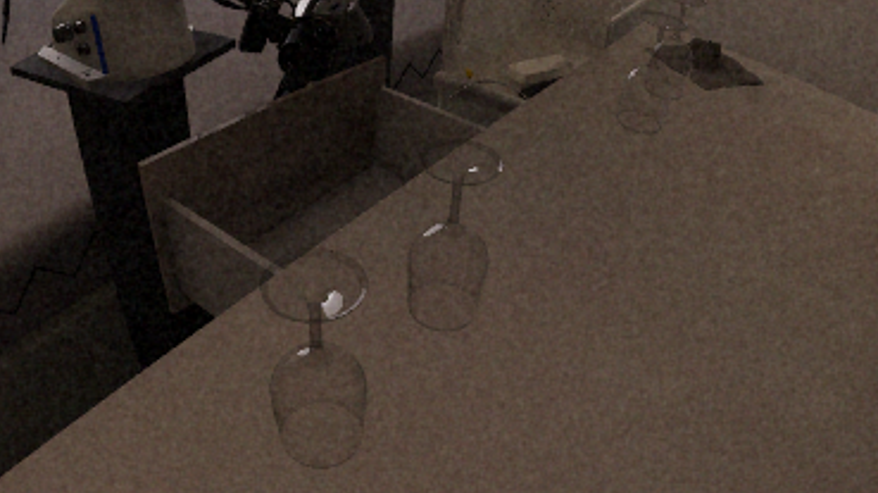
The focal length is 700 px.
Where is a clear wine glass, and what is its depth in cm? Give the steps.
Location: (431, 277)
Edges: (442, 331), (464, 138)
Span in the image = sqrt((464 - 442)**2 + (331 - 138)**2) = 194 px
Physical span ~ 13.7 cm
Depth = focal length * physical span / span in the image = 700 * 13.7 / 194 = 49.4 cm
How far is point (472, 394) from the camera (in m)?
0.460
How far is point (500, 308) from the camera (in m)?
0.524
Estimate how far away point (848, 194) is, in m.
0.691
